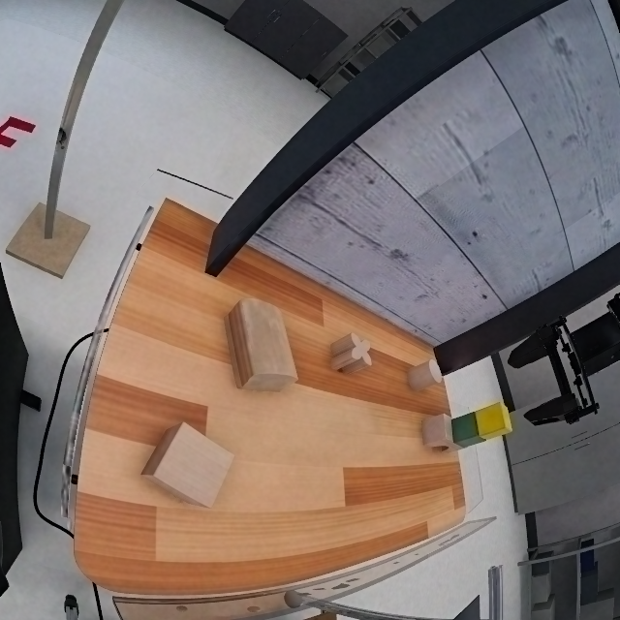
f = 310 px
The yellow block at pixel [491, 426] sits 24.9 centimeters from the camera.
The straight-line distance between the rounded long wooden block at pixel [259, 334] and the wooden arch block at pixel [436, 429] is 22.3 centimeters.
Measured point to point, the spot at [166, 234] and the wooden cylinder at pixel [432, 371] are 28.6 centimeters apart.
Straight-line distance, the green block at pixel [465, 435] to the wooden cube at pixel [184, 451]: 27.1 centimeters.
Of the rounded long wooden block at pixel [259, 334] and the green block at pixel [465, 435], the camera is farther from the green block.
The camera's distance to the wooden arch block at pixel [436, 429] comes out to 28.5 centimeters.
